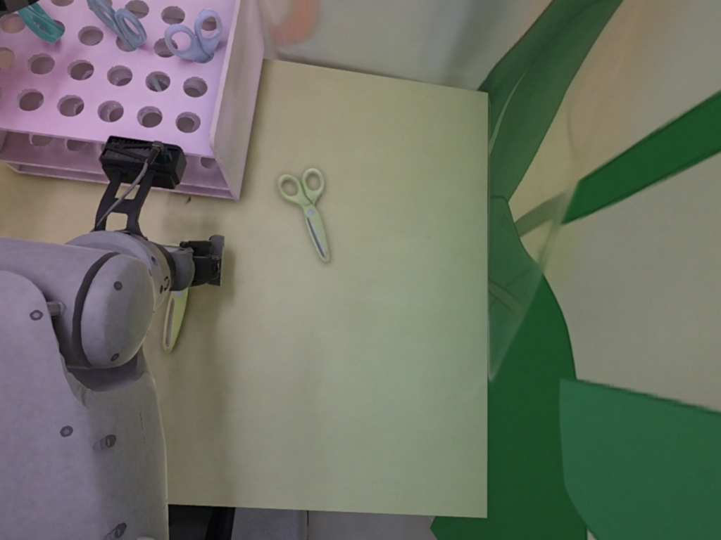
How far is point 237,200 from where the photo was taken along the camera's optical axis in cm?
53.1

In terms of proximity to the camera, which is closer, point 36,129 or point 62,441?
point 62,441

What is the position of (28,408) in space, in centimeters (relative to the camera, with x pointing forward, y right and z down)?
(19.9, -16.6, 6.9)

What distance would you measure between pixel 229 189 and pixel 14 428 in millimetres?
350

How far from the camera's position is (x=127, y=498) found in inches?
8.77

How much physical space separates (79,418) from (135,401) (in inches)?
1.78

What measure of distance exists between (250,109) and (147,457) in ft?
1.46

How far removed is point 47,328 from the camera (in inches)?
8.07

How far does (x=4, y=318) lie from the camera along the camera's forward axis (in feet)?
0.65

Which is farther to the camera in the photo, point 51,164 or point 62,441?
point 51,164

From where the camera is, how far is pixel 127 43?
443mm

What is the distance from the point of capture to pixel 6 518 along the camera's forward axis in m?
0.19

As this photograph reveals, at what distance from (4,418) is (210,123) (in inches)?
12.98

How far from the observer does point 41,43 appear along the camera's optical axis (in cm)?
42.6

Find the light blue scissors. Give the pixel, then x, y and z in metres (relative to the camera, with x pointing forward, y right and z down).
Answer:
(136, 39), at (0.427, -0.240, -0.247)

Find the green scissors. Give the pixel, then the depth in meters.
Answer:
(314, 216), 0.533 meters

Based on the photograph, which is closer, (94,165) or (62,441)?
(62,441)

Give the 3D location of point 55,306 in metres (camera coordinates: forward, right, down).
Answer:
(0.213, -0.163, 0.019)

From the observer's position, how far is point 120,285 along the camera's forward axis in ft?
0.77

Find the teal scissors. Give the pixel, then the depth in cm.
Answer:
[30, 19], 39.4 cm
